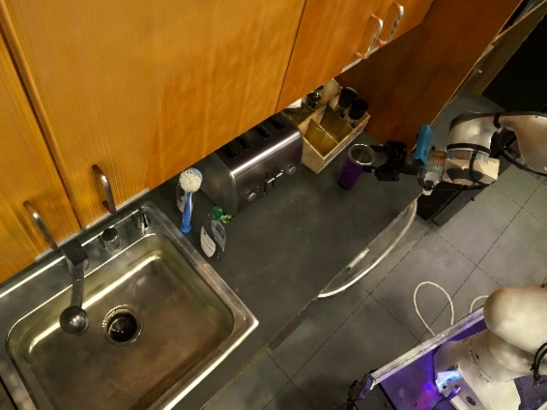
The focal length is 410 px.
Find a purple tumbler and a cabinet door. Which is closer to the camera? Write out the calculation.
Purple tumbler: pixel (365, 156), depth ≈ 131.2 cm
Cabinet door: pixel (323, 51), depth ≈ 84.2 cm
Compare the depths: 84.2 < 131.2
Closer to the camera: cabinet door
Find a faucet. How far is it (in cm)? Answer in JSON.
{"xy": [77, 325], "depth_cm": 84.8}
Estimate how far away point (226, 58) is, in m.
0.63
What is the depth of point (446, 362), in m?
1.04
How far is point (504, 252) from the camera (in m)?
2.33
